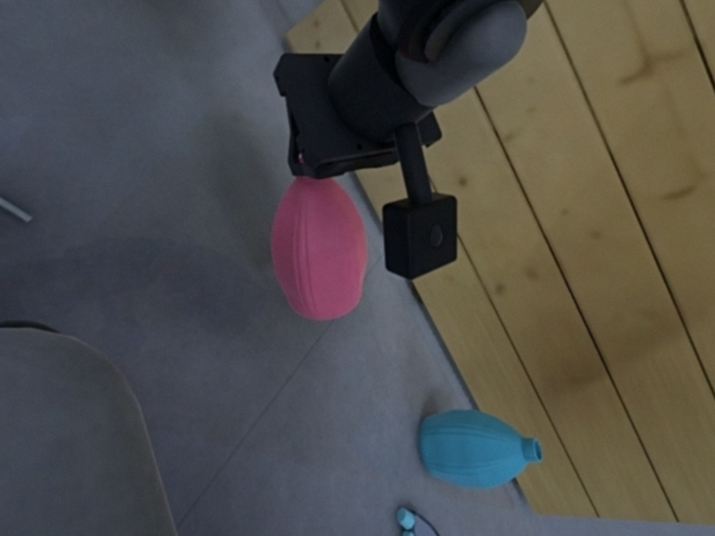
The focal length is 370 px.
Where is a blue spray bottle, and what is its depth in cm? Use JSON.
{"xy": [469, 462], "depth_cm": 44.1}
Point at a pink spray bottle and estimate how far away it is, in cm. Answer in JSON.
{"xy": [329, 233], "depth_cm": 29.6}
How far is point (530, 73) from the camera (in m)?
0.432
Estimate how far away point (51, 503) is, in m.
0.079
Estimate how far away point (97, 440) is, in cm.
9.1
